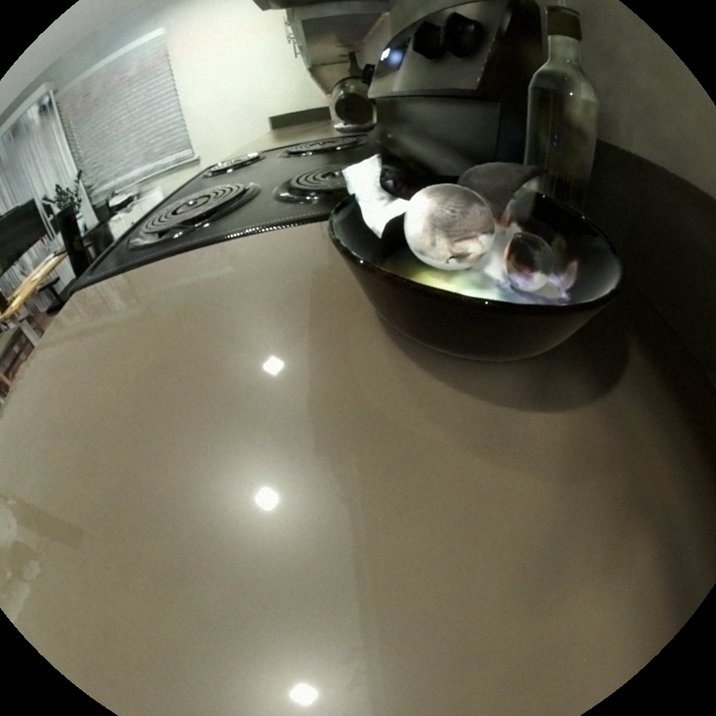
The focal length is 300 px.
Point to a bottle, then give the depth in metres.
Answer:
(570, 105), 0.126 metres

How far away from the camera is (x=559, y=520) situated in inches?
3.48

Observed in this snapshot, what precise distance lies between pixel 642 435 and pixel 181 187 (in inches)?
36.03

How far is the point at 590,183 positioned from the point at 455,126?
7.95 inches

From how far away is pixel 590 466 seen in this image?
0.100 metres

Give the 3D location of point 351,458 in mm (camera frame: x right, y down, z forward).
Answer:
(-2, 41, 119)

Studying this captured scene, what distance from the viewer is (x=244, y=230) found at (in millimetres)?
285

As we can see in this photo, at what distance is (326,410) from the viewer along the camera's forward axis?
0.447 feet

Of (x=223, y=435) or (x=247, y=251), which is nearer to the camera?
(x=223, y=435)

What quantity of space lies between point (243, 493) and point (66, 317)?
0.341m

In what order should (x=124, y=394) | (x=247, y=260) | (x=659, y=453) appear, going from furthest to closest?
(x=247, y=260) → (x=124, y=394) → (x=659, y=453)

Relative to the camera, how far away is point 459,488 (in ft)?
0.347

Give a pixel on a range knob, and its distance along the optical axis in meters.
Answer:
[453,38], 0.170 meters

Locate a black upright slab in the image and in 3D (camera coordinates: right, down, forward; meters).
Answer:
[78,260], at (-1.728, -0.579, 1.221)

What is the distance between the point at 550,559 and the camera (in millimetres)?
79

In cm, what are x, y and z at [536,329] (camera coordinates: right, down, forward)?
(7.0, -1.0, 10.3)

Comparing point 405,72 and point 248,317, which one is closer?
point 248,317

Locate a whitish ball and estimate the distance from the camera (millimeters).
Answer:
(464, 213), 150 millimeters

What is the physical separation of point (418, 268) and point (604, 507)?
17.7cm

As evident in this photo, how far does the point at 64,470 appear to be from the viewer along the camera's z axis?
4.46 inches

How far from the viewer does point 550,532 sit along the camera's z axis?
0.283 ft
